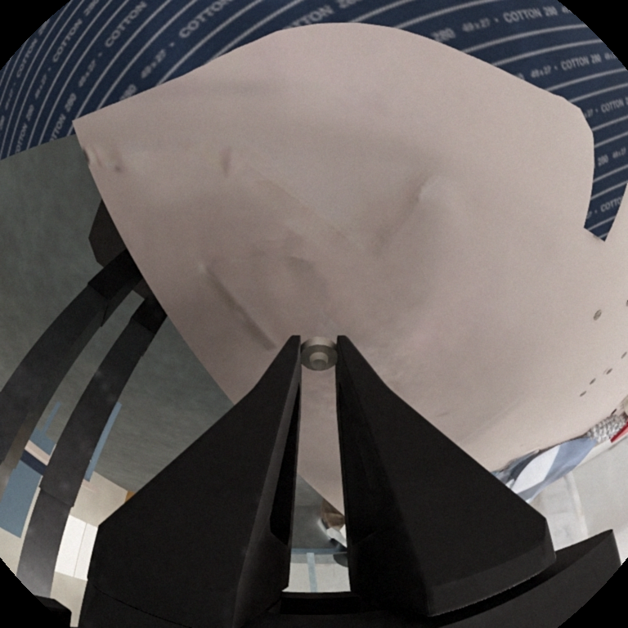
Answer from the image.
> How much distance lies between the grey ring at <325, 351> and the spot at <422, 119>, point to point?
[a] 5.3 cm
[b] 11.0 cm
[b] 11.0 cm
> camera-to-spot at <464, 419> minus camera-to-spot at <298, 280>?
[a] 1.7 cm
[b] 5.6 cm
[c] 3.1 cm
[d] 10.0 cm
[d] 10.0 cm
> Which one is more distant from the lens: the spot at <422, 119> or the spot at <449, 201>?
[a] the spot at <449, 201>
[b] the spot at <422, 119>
[a] the spot at <449, 201>
